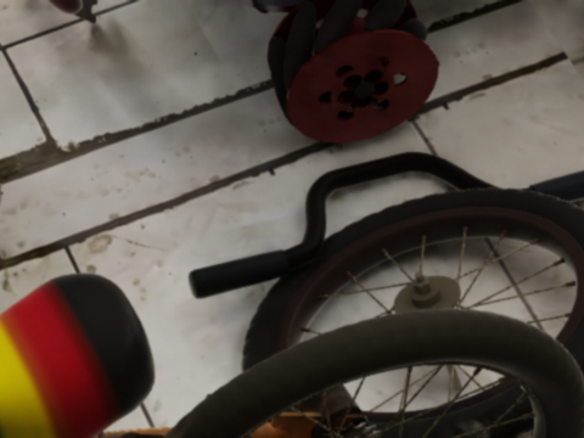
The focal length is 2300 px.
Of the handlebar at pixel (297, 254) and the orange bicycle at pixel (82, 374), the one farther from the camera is the handlebar.
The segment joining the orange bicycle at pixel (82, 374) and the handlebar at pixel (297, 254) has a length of 0.69 m.
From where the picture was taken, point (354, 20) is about 2.41 m away.
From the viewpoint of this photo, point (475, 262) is 2.42 m away.
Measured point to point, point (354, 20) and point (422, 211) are 0.21 m apart.
